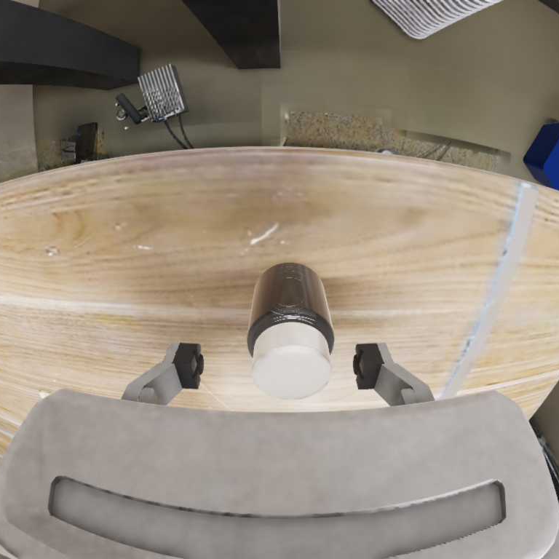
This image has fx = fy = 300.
Moving straight along its axis, the tool tip reaches the level of the black bottle at (289,280) after 1.3 inches.
Aligning the TCP with the point at (485,174) requires a shift to the right.
Compared with the fingertips, the point at (164,221) sits off to the side by 2.9 inches left.
The separation between the fingertips and the point at (522,321) measures 9.7 inches.
Ignoring sideways offset, the point at (164,221) is ahead of the fingertips along the tool axis by 2.5 inches.
The sideways and vertical offset from the gripper's axis to the black bottle at (289,280) is 0.2 inches right and 0.9 inches up.
